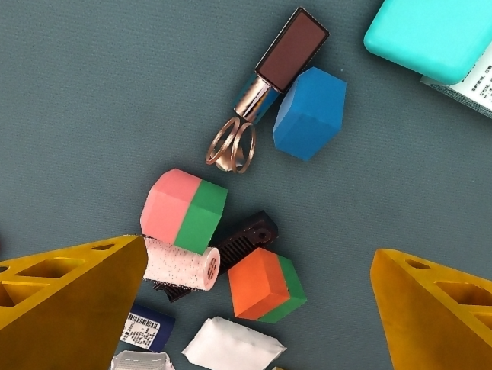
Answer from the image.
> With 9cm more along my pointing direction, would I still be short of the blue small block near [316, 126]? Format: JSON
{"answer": false}
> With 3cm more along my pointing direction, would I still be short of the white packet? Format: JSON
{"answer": true}
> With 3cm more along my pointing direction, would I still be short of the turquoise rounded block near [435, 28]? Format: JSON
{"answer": true}
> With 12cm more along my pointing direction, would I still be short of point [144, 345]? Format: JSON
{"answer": false}
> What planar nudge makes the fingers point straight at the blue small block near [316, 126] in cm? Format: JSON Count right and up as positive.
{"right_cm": 2.5, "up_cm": 3.2}
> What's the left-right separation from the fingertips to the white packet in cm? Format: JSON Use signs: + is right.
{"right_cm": -3.1}
